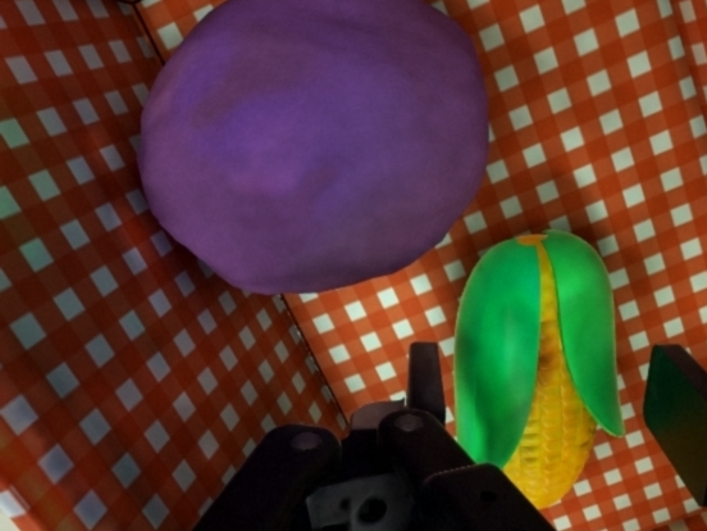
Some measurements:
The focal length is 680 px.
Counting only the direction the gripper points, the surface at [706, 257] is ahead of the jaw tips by 3 centimetres.
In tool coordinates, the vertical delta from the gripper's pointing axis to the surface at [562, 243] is 3 centimetres up.
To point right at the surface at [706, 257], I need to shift 5 centimetres right and 2 centimetres up.
